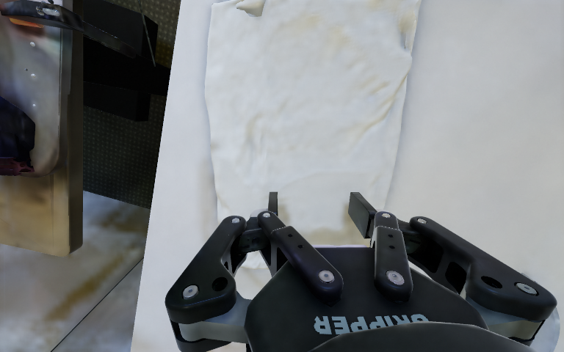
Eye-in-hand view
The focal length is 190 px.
> What distance separates the surface at (302, 54) from the camera?
a: 103 mm
b: 170 mm
b
> How far are the surface at (302, 54) and the surface at (333, 255) from each other?
a: 168 mm
b: 287 mm
a
> Can you measure the surface at (558, 233) to the surface at (146, 279)?
a: 558 mm
b: 929 mm
a
> distance from camera to the surface at (252, 310)?
a: 30 mm
b: 14 mm
c: 140 mm
d: 65 mm
d
> Give me the range from the camera to the surface at (294, 56).
a: 171 mm
b: 111 mm
a
> How far away does the surface at (558, 233) sit from the point where this was shot?
a: 424 mm
b: 142 mm
c: 732 mm
d: 246 mm
d
